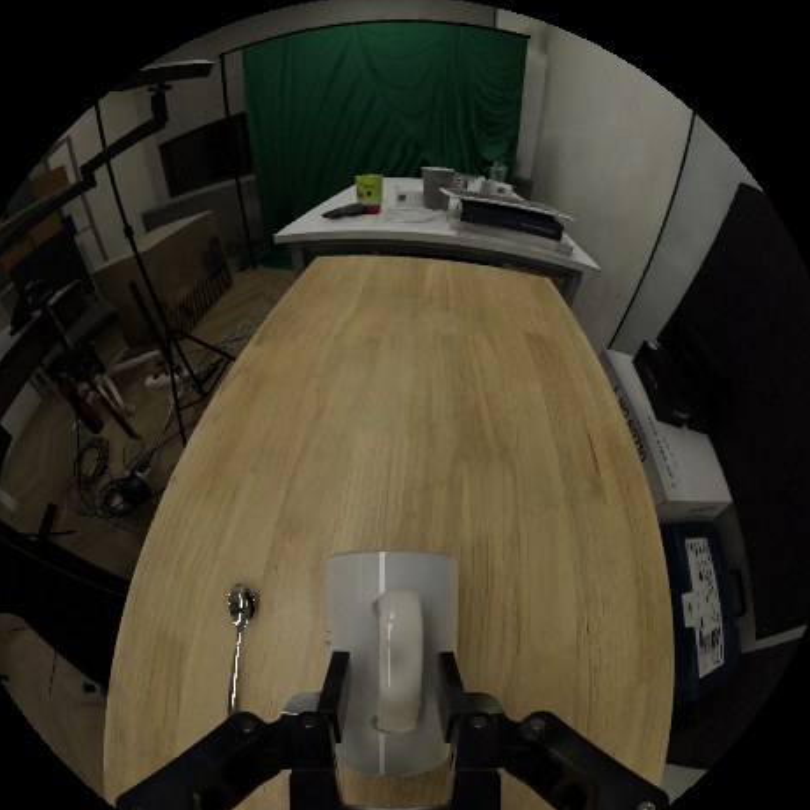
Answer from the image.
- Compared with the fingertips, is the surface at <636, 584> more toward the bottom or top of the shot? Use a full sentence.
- The surface at <636, 584> is closer to the top edge than the fingertips.
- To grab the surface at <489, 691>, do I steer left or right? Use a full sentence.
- Relative to the gripper, the surface at <489, 691> is on the right.
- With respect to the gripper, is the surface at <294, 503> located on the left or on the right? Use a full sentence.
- Relative to the end effector, the surface at <294, 503> falls on the left.
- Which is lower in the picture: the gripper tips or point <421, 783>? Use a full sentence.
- In the picture, point <421, 783> appears lower than the gripper tips.
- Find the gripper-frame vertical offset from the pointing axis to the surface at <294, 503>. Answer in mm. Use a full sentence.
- The gripper's vertical error to the surface at <294, 503>, expressed in its own frame, is 41 mm up.
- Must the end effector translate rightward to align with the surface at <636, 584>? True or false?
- True
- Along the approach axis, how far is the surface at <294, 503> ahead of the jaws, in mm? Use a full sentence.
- The approach-axis offset between the TCP and the surface at <294, 503> is 147 mm.
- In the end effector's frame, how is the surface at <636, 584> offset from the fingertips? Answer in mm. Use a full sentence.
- Measured from the fingertips in the tool frame, the surface at <636, 584> lies 225 mm right, 34 mm down and 89 mm forward.
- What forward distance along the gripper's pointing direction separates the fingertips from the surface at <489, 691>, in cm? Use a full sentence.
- Moving straight along its axis, the tool tip reaches the level of the surface at <489, 691> after 5.2 cm.
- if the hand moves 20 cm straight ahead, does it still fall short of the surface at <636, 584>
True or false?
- False
